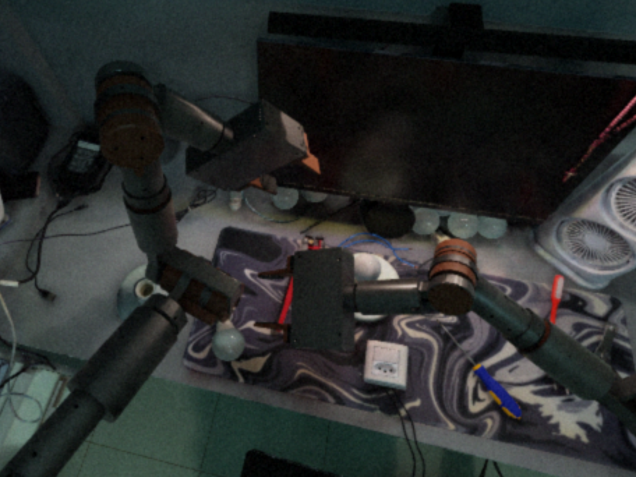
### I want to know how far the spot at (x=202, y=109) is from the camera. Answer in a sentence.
It's 45.8 centimetres away.

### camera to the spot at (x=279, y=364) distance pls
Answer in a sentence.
It's about 78.4 centimetres away.

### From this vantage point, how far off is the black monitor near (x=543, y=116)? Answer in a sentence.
The camera is 62.8 centimetres from the black monitor near (x=543, y=116).

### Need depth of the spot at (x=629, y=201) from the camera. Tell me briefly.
Roughly 72.2 centimetres.

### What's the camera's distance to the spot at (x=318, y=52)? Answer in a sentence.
The depth is 56.5 centimetres.

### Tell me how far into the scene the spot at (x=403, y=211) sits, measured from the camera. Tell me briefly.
Looks like 85.1 centimetres.

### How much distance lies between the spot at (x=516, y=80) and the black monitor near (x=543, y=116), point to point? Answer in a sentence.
They're about 8.2 centimetres apart.

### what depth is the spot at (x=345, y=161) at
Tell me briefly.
Around 74.9 centimetres.

